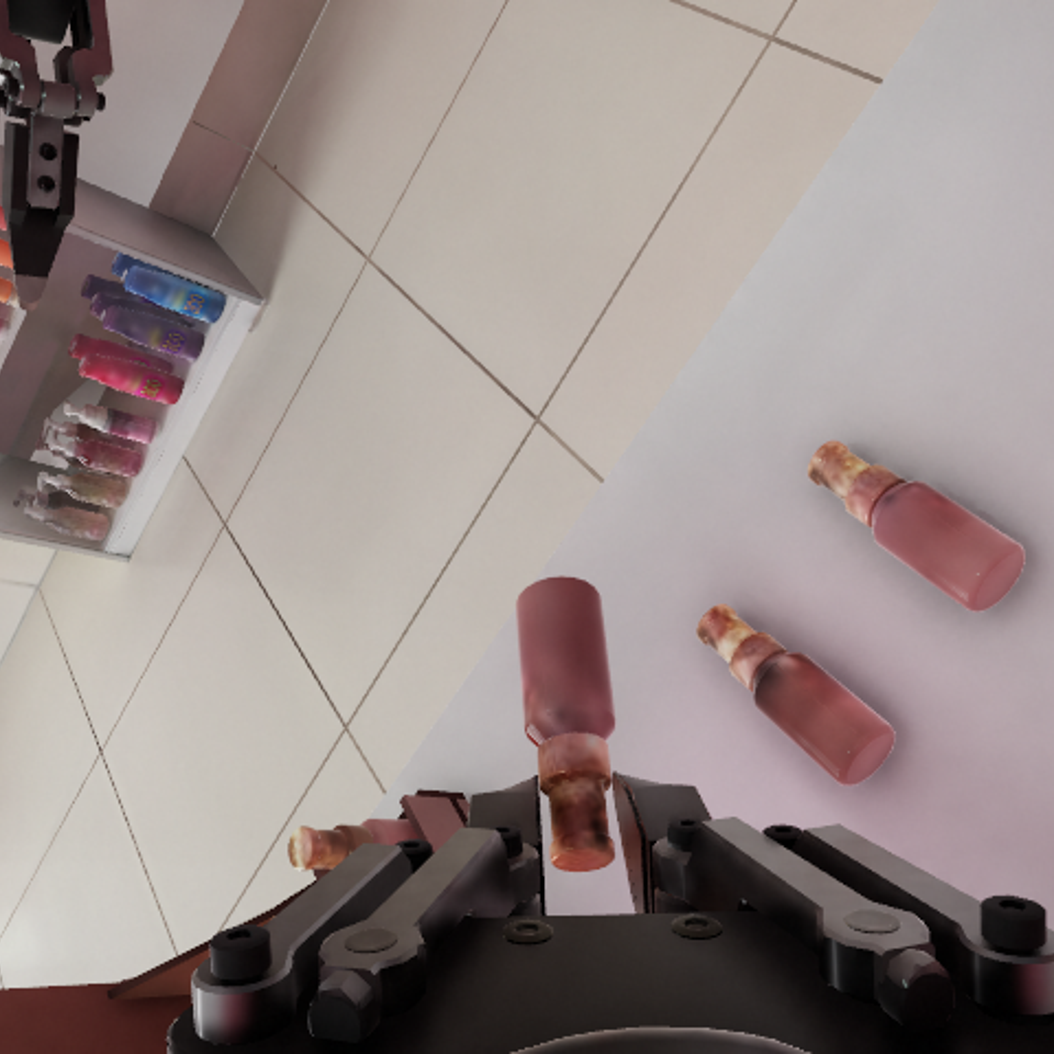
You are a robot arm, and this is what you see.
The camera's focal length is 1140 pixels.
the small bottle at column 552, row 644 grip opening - 1.8 centimeters.
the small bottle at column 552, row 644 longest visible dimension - 6.0 centimeters.
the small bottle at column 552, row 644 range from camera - 23.4 centimeters.
